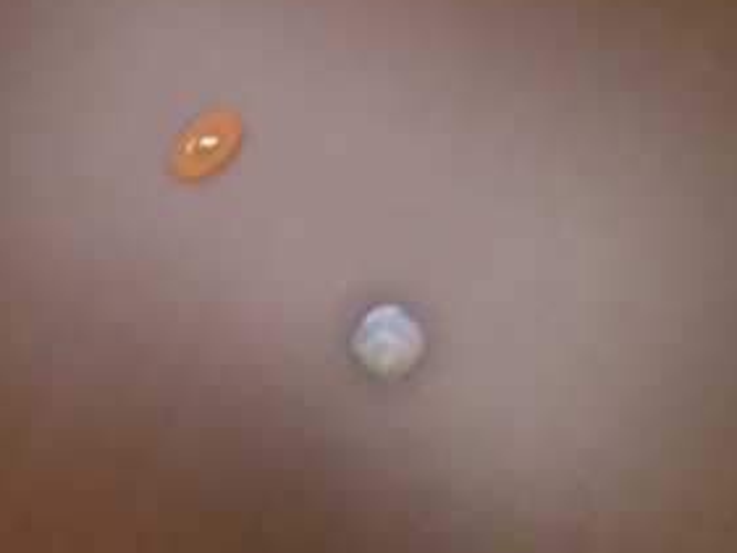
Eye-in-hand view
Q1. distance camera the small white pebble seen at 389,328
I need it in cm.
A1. 27.7 centimetres, roughly.

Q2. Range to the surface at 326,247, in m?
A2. 0.286 metres from the camera.

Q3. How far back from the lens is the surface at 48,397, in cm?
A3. Around 28.3 centimetres.

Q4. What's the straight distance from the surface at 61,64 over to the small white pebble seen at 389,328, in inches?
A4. About 3.7 inches apart.

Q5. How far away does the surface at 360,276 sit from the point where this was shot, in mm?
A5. About 285 millimetres.

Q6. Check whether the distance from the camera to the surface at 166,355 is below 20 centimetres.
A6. no

